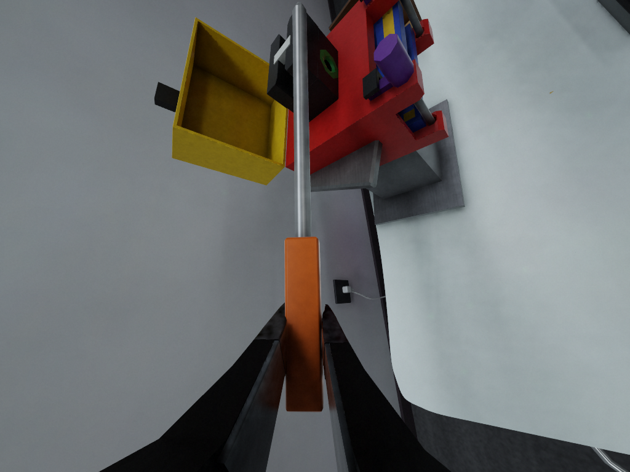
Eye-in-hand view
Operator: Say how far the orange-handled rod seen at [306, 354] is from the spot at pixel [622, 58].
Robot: 42.4 cm.
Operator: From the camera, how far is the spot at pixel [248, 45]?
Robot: 84.9 cm.
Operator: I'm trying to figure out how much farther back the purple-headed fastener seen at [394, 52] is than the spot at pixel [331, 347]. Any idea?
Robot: 5.4 cm.
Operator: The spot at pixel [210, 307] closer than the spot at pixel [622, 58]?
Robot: Nope.
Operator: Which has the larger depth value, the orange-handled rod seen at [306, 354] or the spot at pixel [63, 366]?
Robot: The spot at pixel [63, 366].
